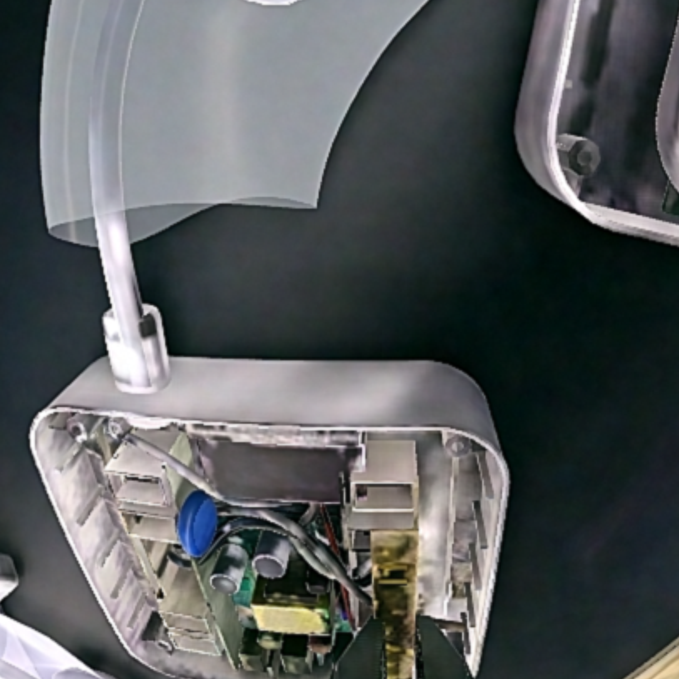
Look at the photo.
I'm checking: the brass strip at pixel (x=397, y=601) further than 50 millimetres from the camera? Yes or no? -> Yes
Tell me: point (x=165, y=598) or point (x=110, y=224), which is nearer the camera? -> point (x=110, y=224)
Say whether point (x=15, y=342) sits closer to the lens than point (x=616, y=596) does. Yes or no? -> Yes
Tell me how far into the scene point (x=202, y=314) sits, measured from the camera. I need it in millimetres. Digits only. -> 118
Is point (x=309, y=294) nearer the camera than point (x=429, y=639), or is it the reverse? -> point (x=429, y=639)
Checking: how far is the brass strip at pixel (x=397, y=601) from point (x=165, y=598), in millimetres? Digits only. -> 68
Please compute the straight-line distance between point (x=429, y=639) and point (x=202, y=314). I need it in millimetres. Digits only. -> 82
